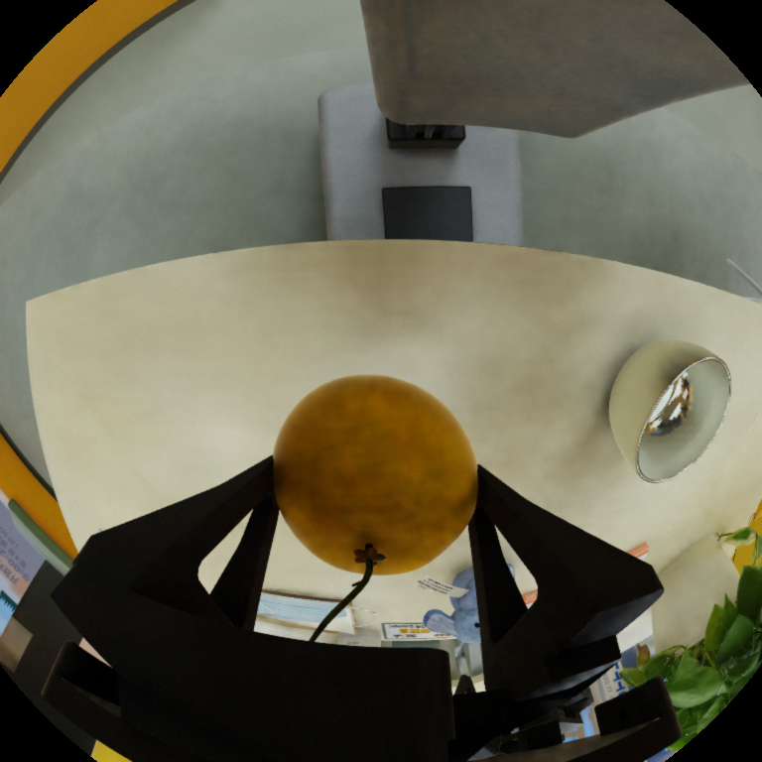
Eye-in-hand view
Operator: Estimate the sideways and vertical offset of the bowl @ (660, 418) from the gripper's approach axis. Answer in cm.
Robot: It's 25.1 cm right and 4.4 cm down.
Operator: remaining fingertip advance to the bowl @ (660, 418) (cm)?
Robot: 9.9 cm more.
